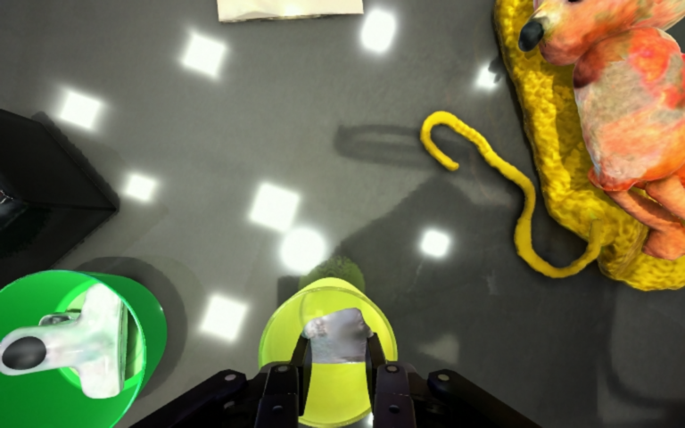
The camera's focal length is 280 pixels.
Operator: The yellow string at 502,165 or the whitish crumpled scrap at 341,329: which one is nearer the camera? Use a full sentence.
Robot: Between the whitish crumpled scrap at 341,329 and the yellow string at 502,165, the nearer to the camera turns out to be the whitish crumpled scrap.
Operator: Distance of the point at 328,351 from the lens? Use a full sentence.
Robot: Measured from the camera, the point at 328,351 is 5.9 inches away.
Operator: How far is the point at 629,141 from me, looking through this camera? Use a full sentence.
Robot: The camera is separated from the point at 629,141 by 6.5 inches.
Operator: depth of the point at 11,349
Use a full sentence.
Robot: The estimated depth of the point at 11,349 from the camera is 7.4 inches.
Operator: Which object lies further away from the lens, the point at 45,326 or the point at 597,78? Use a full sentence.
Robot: Between the point at 45,326 and the point at 597,78, the greater distance from the camera belongs to the point at 45,326.
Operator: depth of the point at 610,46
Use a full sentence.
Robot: The distance from the camera to the point at 610,46 is 6.5 inches.
